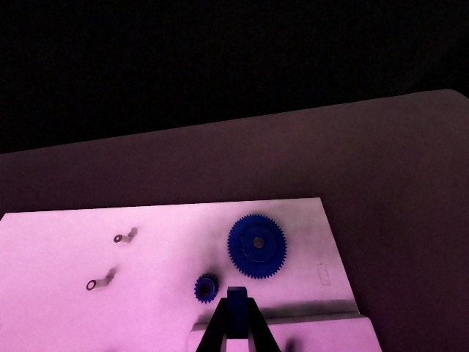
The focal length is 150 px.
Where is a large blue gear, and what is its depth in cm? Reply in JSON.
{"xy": [272, 237], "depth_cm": 15.1}
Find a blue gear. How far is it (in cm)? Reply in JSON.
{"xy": [203, 296], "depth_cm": 13.2}
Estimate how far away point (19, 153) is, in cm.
23.1
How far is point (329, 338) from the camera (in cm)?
12.1
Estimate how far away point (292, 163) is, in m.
0.23
